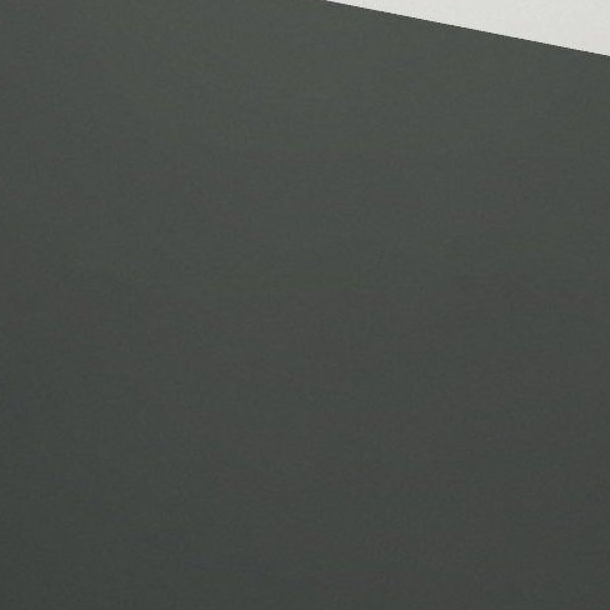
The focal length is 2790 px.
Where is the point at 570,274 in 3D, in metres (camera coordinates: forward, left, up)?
(0.424, -0.040, 0.005)

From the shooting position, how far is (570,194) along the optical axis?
444mm

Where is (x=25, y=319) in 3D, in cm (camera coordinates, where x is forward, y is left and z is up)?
(42.5, 4.2, -0.2)

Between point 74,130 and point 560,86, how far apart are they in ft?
0.27

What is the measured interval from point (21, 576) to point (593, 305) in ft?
0.32

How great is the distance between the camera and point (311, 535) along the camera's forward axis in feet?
1.23

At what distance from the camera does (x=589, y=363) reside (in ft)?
1.33

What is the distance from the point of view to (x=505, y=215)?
44.0 centimetres

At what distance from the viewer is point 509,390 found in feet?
1.31

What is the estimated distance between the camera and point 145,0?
0.51 metres

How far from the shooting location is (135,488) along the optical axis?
38.8 cm

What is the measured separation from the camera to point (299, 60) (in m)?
0.49

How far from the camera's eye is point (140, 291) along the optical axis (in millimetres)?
429

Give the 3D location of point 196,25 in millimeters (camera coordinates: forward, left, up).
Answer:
(502, 19, 50)

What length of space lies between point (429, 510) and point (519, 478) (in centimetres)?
1.4
